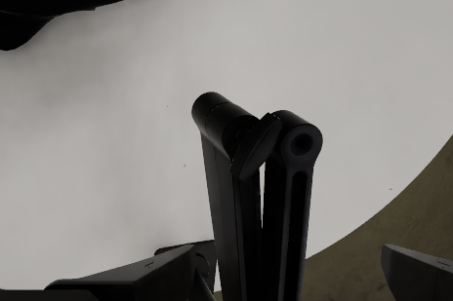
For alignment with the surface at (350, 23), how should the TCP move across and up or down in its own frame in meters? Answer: 0.090 meters to the right, 0.095 meters up.
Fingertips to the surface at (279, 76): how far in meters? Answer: 0.319 meters.
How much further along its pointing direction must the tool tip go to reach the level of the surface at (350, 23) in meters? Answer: 0.352 meters.
